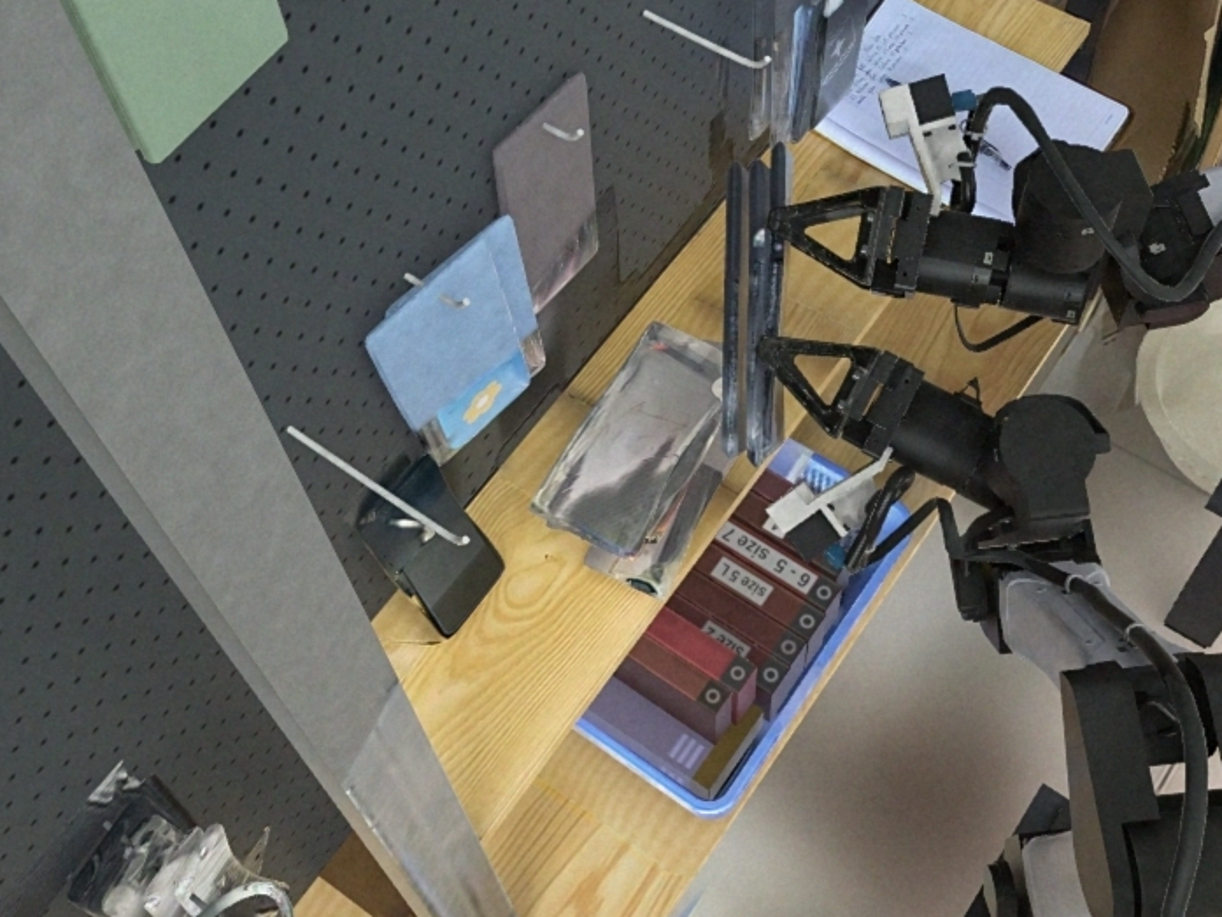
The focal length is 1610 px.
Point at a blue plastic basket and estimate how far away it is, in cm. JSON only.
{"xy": [737, 786], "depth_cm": 134.9}
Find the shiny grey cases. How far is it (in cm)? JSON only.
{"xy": [653, 419], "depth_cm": 124.9}
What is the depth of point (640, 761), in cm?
136.7
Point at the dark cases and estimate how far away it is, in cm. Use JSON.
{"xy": [753, 199], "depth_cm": 104.5}
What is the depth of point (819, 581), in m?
1.476
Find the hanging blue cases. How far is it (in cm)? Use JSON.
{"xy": [442, 395], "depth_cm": 111.4}
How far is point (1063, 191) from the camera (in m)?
0.963
